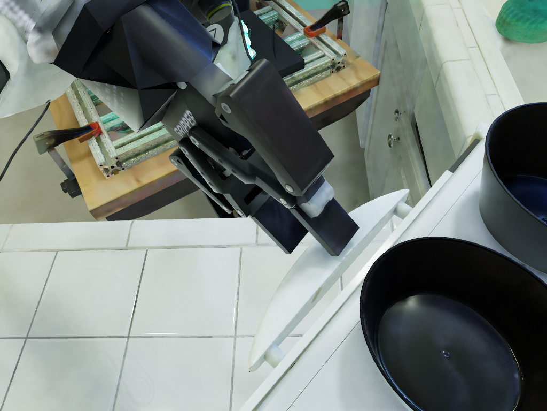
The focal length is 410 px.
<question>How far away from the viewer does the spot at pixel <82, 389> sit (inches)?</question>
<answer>15.7 in or so.</answer>
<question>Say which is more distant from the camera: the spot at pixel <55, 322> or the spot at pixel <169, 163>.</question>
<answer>Farther: the spot at pixel <169, 163></answer>
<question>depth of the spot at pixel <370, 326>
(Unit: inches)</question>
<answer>About 7.5 in from the camera.</answer>
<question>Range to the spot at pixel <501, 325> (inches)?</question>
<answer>I'd say 7.9 in.</answer>
